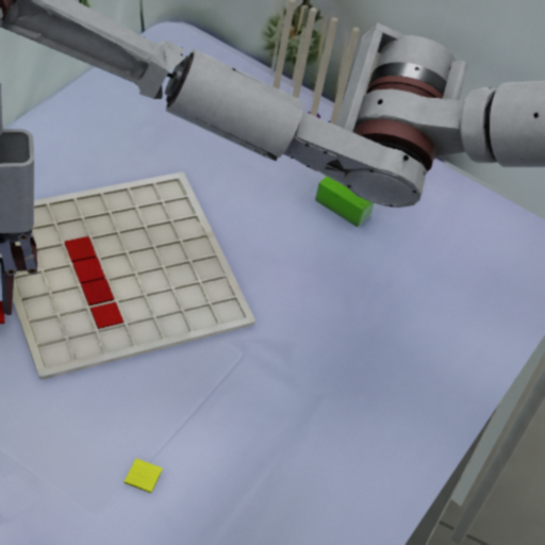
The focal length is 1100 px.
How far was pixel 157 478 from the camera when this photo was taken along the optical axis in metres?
0.963

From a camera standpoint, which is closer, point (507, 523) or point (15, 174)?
point (15, 174)

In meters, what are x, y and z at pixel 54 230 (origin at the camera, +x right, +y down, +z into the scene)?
(-0.224, -0.043, 1.135)

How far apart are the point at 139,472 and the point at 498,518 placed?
40.94 inches

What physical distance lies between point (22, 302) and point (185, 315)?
0.516ft

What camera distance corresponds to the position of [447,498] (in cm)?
154.9

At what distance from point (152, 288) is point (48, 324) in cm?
11.1

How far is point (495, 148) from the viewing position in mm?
848

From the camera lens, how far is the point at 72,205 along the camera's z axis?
1161mm

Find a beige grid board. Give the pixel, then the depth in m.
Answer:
(190,302), 1.097 m

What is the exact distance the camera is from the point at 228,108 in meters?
0.842

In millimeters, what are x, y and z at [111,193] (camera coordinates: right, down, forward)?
(-173, -85, 1181)

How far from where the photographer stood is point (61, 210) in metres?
1.154

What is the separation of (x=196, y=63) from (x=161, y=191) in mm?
370

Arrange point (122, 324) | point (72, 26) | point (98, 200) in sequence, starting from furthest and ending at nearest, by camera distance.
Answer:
point (98, 200)
point (122, 324)
point (72, 26)

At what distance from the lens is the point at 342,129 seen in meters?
0.872

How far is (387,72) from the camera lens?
2.982ft

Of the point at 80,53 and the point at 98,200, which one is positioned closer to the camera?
the point at 80,53
